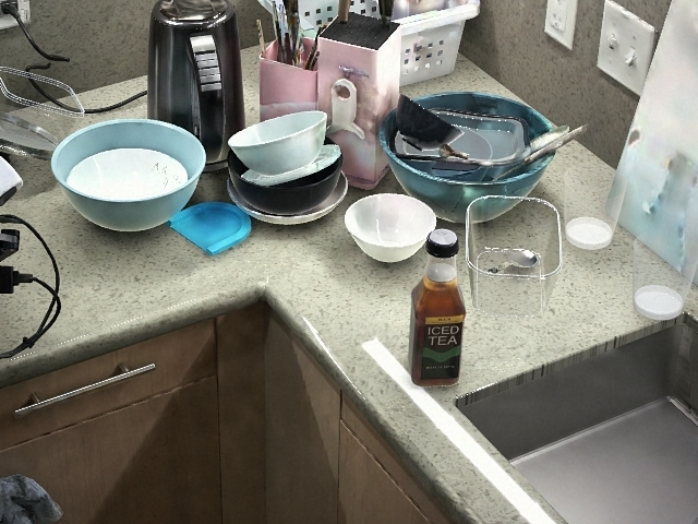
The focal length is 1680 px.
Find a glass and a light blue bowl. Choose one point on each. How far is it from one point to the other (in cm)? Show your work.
Glass: at (666, 266), depth: about 232.7 cm
Light blue bowl: at (147, 212), depth: about 235.5 cm
Offset across the image: about 72.4 cm
Depth offset = 235.5 - 232.7 = 2.8 cm
Distance = sqrt(offset across the image^2 + depth offset^2) = sqrt(72.4^2 + 2.8^2) = 72.5 cm
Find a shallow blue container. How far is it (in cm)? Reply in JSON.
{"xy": [224, 224], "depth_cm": 245.0}
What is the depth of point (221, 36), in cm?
246.1
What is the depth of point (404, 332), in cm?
226.0
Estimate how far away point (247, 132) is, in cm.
250.4
